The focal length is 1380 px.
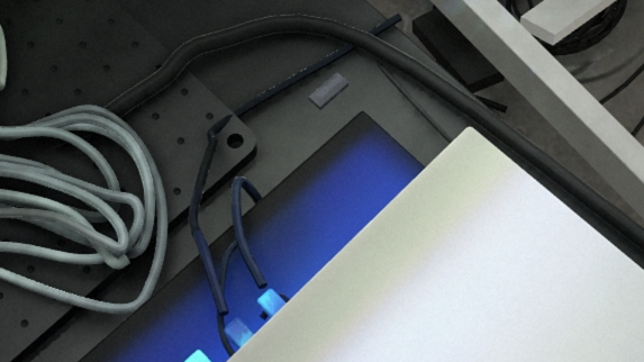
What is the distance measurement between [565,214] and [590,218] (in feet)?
0.501

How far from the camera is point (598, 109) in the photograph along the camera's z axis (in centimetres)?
150.8

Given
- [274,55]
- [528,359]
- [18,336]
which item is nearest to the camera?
[528,359]

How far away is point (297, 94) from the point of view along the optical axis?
36.61 inches

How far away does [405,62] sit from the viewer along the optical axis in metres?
0.921

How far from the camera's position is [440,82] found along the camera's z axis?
913 mm

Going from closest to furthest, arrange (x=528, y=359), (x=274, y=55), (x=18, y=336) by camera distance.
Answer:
1. (x=528, y=359)
2. (x=18, y=336)
3. (x=274, y=55)

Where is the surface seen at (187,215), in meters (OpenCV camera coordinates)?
(-0.088, 0.022, 0.897)

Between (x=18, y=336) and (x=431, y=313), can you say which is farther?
(x=18, y=336)

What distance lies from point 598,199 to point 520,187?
14.8cm

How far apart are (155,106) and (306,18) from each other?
0.118 meters

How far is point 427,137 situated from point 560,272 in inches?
8.33

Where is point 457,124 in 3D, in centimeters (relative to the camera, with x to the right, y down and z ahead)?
(9.0, -3.8, 91.4)

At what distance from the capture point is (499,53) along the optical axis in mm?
1580

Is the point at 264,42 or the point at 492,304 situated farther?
the point at 264,42

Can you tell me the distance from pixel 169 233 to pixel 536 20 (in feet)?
2.540

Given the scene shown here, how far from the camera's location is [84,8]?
3.123 feet

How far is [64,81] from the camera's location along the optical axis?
3.052ft

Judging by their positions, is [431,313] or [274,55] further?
[274,55]

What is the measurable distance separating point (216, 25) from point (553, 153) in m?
0.839

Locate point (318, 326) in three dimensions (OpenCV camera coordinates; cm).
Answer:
(-0.2, 7.6, 71.8)

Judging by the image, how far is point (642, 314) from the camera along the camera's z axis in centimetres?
71.0

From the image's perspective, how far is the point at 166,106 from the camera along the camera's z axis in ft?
3.012
